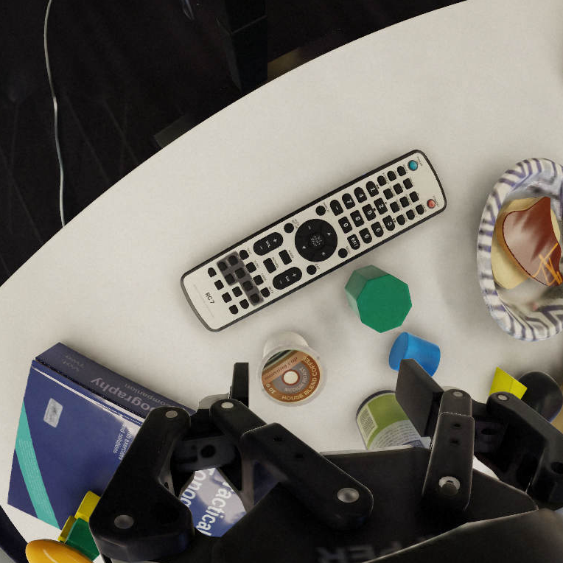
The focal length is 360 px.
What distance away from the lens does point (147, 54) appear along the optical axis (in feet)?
2.947

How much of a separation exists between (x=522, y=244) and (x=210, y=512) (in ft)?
1.139

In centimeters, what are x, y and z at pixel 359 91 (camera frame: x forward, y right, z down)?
(25.0, 6.3, -14.9)

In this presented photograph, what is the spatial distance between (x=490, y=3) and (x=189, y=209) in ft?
1.166

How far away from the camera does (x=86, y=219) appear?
0.847ft

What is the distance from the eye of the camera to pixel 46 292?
266mm

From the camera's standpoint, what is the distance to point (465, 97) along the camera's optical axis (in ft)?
0.829

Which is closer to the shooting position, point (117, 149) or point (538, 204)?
point (538, 204)

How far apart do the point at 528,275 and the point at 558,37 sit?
0.270 metres

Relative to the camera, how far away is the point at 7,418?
0.287 meters

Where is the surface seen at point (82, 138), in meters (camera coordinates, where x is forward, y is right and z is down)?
(0.933, -0.606, -0.457)

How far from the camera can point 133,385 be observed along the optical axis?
275 mm

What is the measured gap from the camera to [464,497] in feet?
0.209

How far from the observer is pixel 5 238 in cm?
97.0

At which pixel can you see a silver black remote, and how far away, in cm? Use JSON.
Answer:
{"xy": [296, 239], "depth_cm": 24.5}

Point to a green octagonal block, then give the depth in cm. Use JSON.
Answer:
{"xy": [364, 289], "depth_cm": 23.3}

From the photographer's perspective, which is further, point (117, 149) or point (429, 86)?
point (117, 149)

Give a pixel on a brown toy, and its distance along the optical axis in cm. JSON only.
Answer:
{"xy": [542, 254], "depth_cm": 25.5}

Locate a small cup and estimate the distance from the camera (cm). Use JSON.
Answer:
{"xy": [291, 371], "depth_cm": 23.6}

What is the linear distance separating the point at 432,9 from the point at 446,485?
4.477ft

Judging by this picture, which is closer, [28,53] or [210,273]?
[210,273]
